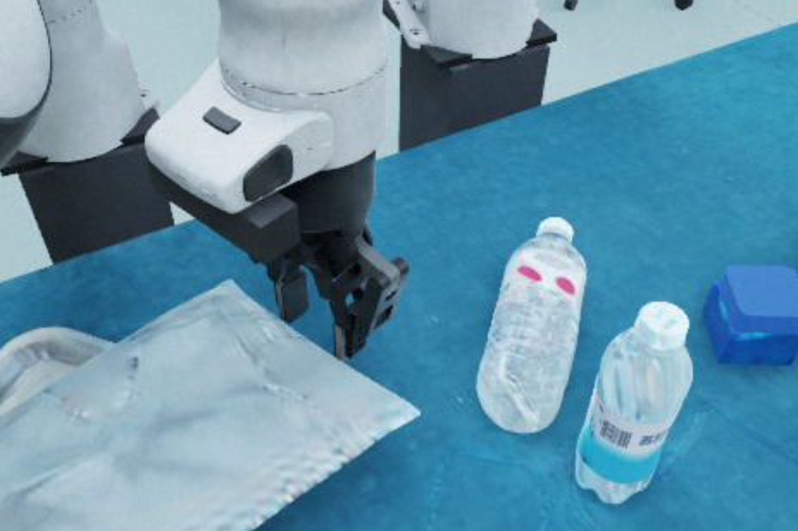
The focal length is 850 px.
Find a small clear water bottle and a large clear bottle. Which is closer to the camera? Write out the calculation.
Small clear water bottle: at (623, 428), depth ≈ 54.9 cm
Large clear bottle: at (523, 404), depth ≈ 63.1 cm
Comparison: 54.9 < 63.1
Answer: small clear water bottle
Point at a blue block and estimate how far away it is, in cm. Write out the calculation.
Position in the image: (748, 324)
Edges: (756, 265), (756, 365)
Size in the image = 365 - 265 = 100 px
Actual size ≈ 8.3 cm
Depth = focal length × actual size / size in the image = 850 × 8.3 / 100 = 70.6 cm
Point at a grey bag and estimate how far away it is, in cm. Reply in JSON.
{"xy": [95, 524], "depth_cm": 45.4}
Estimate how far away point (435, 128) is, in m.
1.11
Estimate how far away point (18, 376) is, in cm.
67.8
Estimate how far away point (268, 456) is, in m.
0.50
